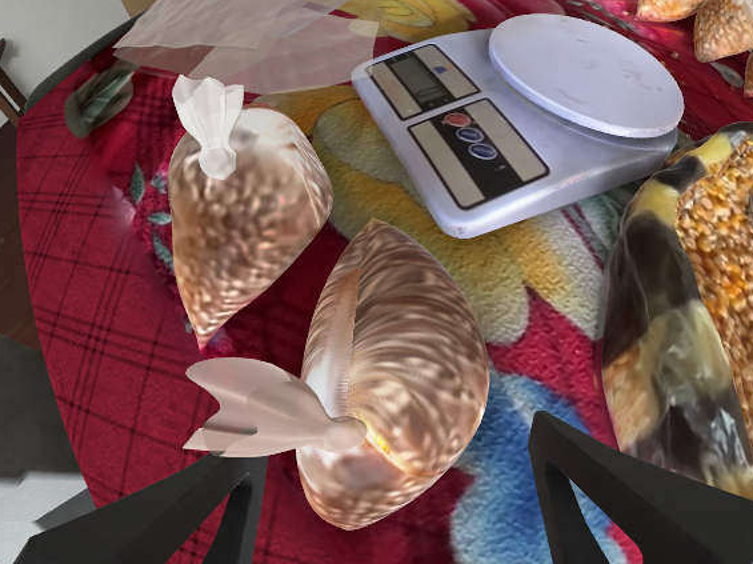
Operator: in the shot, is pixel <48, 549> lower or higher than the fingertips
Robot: lower
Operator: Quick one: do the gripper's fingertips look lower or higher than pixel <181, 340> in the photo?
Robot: lower
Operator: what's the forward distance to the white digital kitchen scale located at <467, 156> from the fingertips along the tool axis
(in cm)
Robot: 12.9
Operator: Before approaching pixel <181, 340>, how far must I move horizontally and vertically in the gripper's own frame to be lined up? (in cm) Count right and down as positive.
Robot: -11.0, 1.6
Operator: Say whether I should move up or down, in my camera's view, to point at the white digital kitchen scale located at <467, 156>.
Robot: up
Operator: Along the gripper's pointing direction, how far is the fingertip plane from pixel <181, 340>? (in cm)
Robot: 8.0
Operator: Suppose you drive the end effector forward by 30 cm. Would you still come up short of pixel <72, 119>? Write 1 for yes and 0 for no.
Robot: 0
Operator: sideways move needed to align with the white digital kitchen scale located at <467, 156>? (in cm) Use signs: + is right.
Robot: 4.0
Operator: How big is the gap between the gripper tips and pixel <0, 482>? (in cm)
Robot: 34.8
